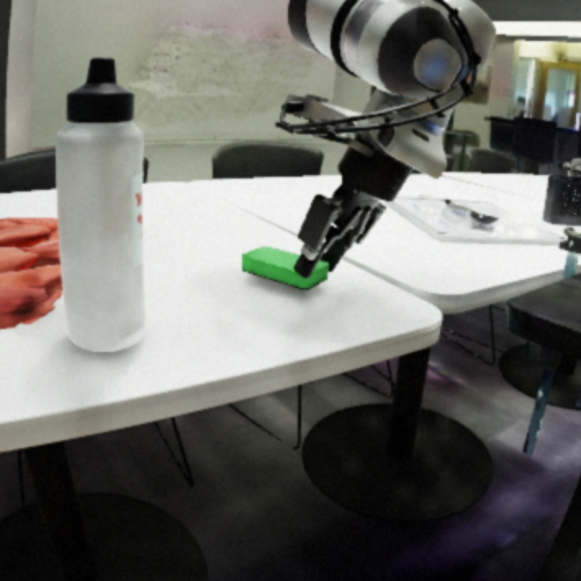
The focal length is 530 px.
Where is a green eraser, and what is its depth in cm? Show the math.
Pixel: (254, 259)
Edges: (242, 255), (327, 279)
Span in pixels = √((327 - 242)² + (279 - 255)²) = 88 px
Physical span ≈ 11.1 cm
Distance from the camera = focal length · physical span / span in pixels = 530 · 11.1 / 88 = 66.9 cm
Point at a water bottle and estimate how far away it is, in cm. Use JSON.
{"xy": [102, 172], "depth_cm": 39.8}
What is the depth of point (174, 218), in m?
0.930
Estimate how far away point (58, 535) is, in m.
0.805
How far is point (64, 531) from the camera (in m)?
0.806
